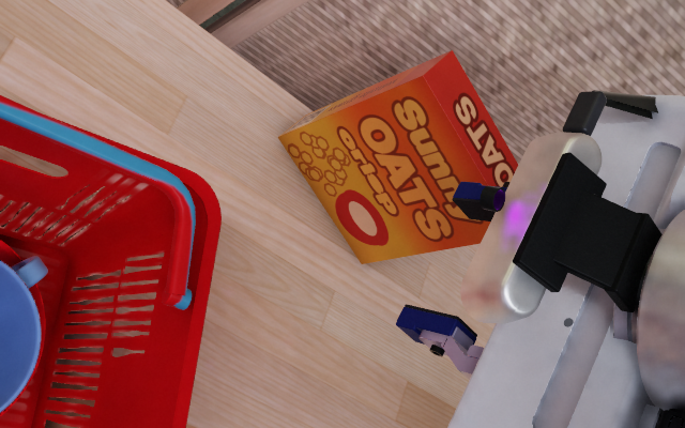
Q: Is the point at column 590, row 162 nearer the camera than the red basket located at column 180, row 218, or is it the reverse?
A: The point at column 590, row 162.
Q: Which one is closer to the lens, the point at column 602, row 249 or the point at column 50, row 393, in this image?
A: The point at column 602, row 249.
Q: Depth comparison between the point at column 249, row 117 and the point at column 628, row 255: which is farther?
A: The point at column 249, row 117.
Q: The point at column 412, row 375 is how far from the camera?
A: 0.694 m.
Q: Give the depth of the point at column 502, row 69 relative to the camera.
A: 0.580 m.
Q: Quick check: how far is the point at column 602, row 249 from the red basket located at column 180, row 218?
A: 0.208 m.
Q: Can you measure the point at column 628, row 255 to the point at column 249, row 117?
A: 0.380 m.
